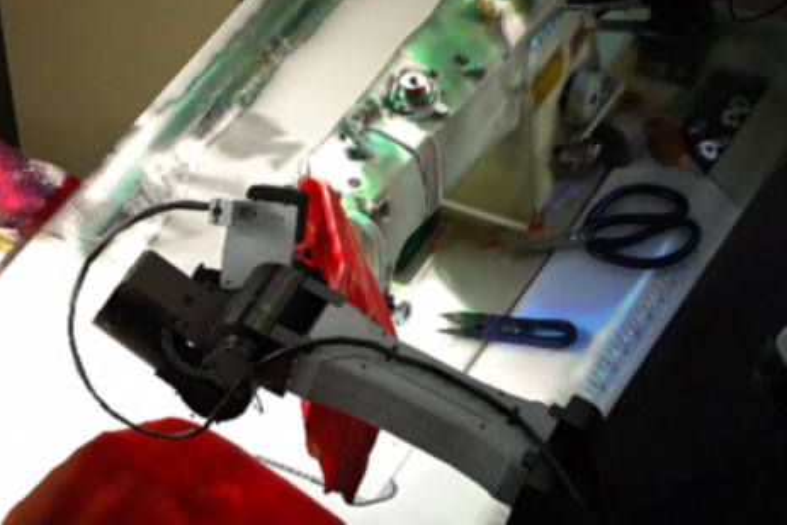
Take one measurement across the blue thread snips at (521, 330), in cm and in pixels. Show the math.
Real size ~ 11.0 cm
Edge pixels: (459, 325), (577, 336)
Apparent size = sqrt((577 - 459)**2 + (336 - 325)**2) = 119 px
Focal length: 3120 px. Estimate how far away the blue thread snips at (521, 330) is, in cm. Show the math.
Distance = focal length * real size / apparent size = 3120 * 11.0 / 119 = 288.4 cm
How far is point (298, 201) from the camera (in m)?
2.27
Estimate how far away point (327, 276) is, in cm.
245.8
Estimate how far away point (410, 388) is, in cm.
214.2
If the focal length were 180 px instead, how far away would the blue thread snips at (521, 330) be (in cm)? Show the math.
Distance = focal length * real size / apparent size = 180 * 11.0 / 119 = 16.6 cm
